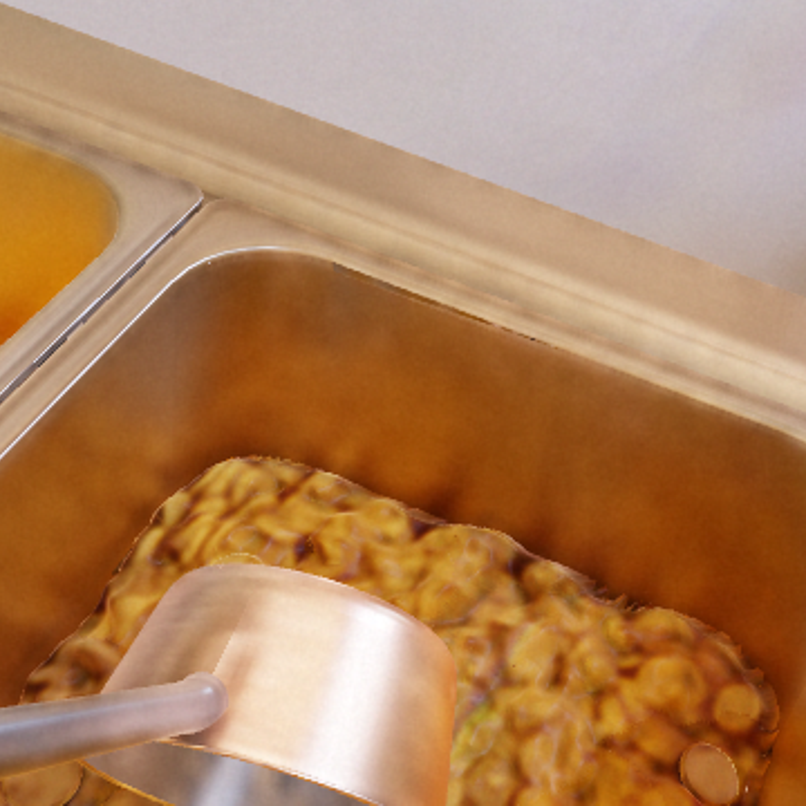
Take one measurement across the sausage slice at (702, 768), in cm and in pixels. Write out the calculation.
Actual size ≈ 2.8 cm
Edge pixels: (685, 751), (734, 800)
Size in the image = √((734 - 685)² + (800 - 751)²) = 69 px
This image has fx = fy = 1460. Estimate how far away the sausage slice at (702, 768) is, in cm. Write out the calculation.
Distance = focal length × actual size / size in the image = 1460 × 2.8 / 69 = 59.2 cm
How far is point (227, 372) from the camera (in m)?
0.653
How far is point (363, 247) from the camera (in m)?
0.633
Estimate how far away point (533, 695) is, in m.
0.607
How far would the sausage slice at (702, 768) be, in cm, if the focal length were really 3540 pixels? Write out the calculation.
Distance = focal length × actual size / size in the image = 3540 × 2.8 / 69 = 143.7 cm
